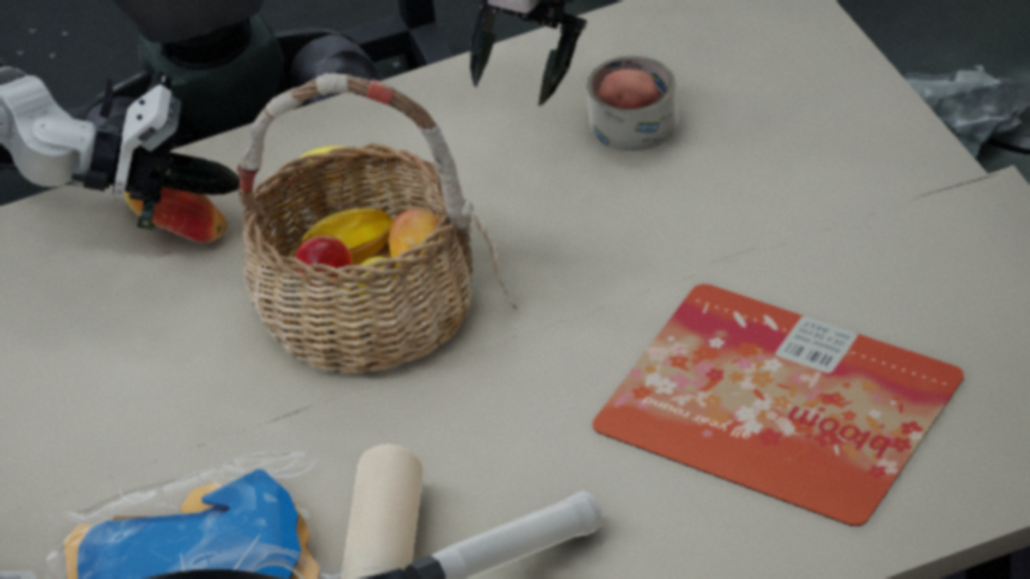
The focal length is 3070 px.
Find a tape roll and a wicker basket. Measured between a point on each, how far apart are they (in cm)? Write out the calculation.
Tape roll: pixel (644, 119), depth ≈ 292.5 cm
Wicker basket: pixel (383, 340), depth ≈ 273.0 cm
Difference in the image plane ≈ 31.6 cm
Depth difference = 292.5 − 273.0 = 19.5 cm
Total distance = √(difference in the image plane² + depth difference²) = √(31.6² + 19.5²) = 37.1 cm
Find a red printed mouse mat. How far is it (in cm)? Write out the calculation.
Pixel: (768, 381)
Edges: (645, 351), (915, 450)
Apparent size = √((915 − 645)² + (450 − 351)²) = 288 px
Physical size ≈ 26.5 cm
Distance from the camera = focal length × physical size ÷ apparent size = 3070 × 26.5 ÷ 288 = 282.5 cm
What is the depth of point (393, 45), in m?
4.219
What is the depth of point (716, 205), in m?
2.884
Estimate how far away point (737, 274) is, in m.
2.813
